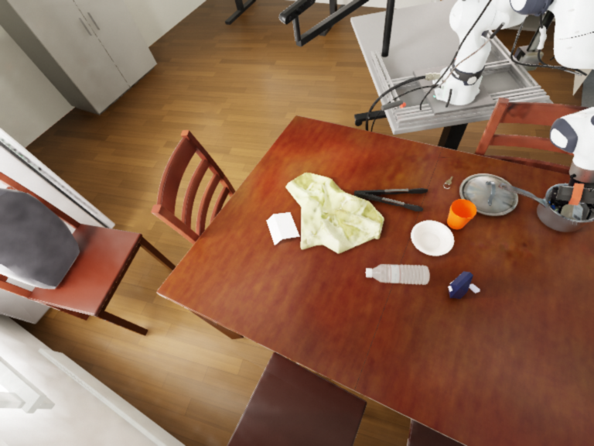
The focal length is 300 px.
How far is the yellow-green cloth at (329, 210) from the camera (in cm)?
114.1
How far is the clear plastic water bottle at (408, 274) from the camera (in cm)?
92.1
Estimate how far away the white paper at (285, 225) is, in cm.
112.2
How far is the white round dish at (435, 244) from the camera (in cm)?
97.0
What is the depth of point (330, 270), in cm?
105.3
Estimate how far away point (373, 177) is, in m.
1.246
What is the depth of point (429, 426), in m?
0.788
